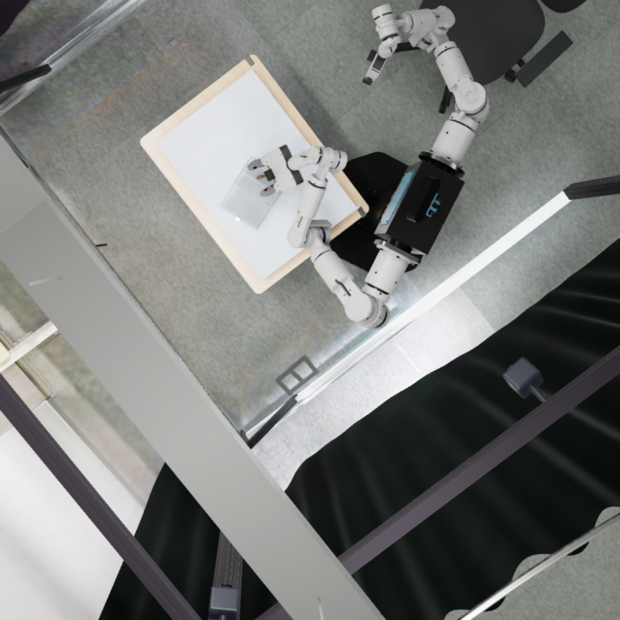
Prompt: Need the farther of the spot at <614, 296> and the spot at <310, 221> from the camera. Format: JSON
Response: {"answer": "spot at <614, 296>"}

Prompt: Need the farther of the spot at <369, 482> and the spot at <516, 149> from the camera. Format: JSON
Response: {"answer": "spot at <516, 149>"}

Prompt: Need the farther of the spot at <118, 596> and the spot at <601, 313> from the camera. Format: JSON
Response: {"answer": "spot at <601, 313>"}

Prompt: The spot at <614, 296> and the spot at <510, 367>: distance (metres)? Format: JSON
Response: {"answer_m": 1.68}

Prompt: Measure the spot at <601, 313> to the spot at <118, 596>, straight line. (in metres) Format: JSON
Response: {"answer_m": 2.19}

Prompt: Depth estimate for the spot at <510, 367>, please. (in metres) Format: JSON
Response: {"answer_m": 1.94}

